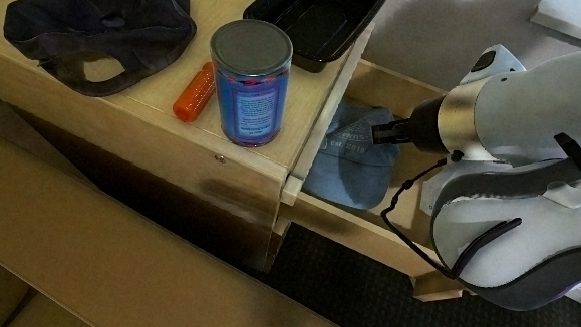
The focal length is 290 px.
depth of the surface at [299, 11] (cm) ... 47.7
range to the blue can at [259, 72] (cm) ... 24.1
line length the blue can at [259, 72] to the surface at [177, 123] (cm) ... 14.7
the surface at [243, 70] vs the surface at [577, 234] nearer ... surface at [577, 234]
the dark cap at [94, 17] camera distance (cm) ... 38.1
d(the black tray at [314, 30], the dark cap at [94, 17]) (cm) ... 30.9
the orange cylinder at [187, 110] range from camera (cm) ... 31.7
